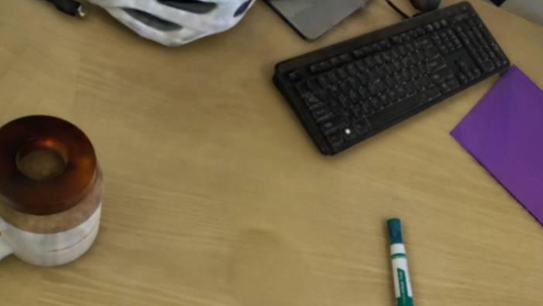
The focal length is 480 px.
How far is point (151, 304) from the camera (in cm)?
46.3
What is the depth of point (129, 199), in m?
0.500
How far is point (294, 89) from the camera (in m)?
0.610
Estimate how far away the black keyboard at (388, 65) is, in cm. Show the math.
Actual span ≈ 14.2 cm
Edge pixels: (371, 31), (413, 116)
Span in pixels = sqrt((413 - 371)^2 + (116 - 31)^2) = 95 px
Distance from the camera = focal length * actual span / span in pixels = 480 * 14.2 / 95 = 71.7 cm
